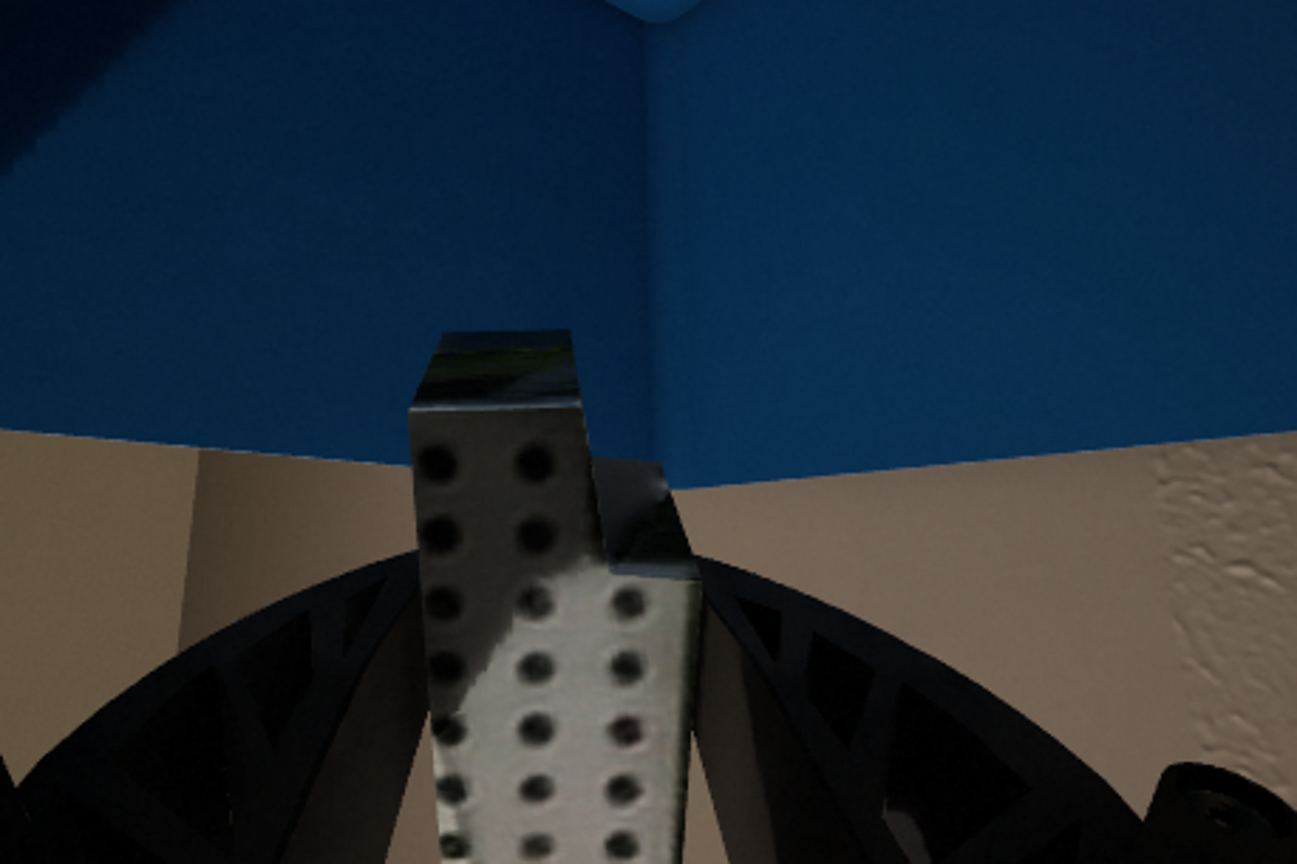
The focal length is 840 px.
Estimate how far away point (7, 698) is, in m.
1.24
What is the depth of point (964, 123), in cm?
32.5
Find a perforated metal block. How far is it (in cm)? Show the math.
Position in the image: (533, 735)
Opposite edges: (422, 610), (702, 590)
Size in pixels = √((702 − 422)² + (610 − 590)²) = 281 px
Real size ≈ 3.1 cm
Distance = focal length × real size / size in pixels = 840 × 3.1 / 281 = 9.3 cm
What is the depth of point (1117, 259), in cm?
27.8
